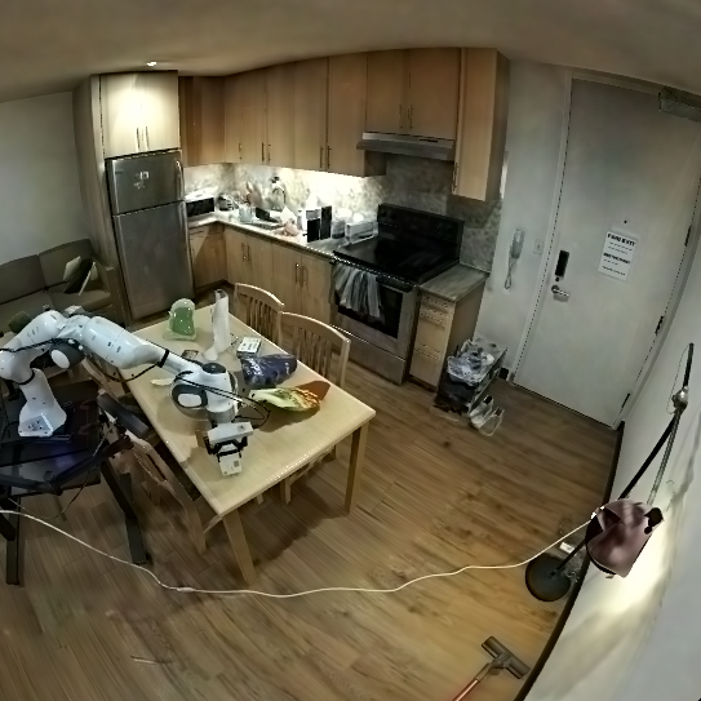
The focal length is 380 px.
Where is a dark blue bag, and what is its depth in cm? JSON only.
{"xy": [276, 369], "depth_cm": 165.0}
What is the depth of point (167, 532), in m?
1.65
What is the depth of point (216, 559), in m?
1.54
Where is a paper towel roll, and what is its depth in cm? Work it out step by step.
Pixel: (225, 340)
Endpoints: (213, 360), (228, 295)
Size in pixels = √((228 − 213)² + (360 − 295)²) = 67 px
Real size ≈ 32.4 cm
Depth = focal length × real size ÷ size in pixels = 380 × 32.4 ÷ 67 = 183.8 cm
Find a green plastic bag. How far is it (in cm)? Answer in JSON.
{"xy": [183, 316], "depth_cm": 196.3}
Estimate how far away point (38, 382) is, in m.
1.10
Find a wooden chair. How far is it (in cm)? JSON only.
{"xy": [266, 297], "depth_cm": 224.4}
